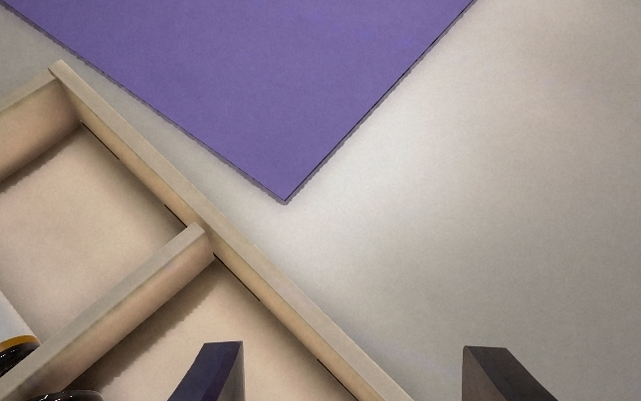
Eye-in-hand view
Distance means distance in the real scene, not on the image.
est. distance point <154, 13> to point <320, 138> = 10.5 centimeters
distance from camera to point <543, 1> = 27.2 centimeters
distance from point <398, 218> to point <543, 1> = 14.7 centimeters
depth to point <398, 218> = 21.2 centimeters
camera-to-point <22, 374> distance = 15.5 centimeters
